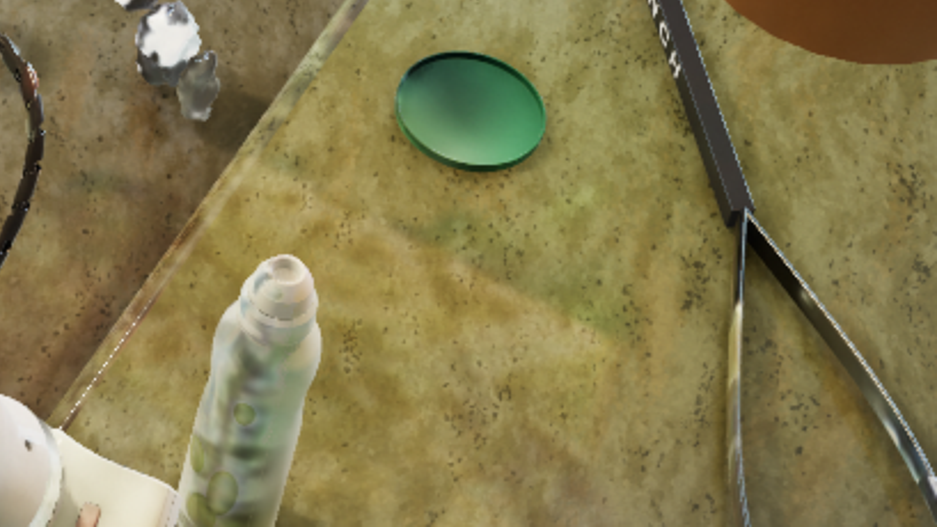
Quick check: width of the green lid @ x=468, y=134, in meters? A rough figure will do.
0.1 metres
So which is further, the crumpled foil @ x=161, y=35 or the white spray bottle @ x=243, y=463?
the crumpled foil
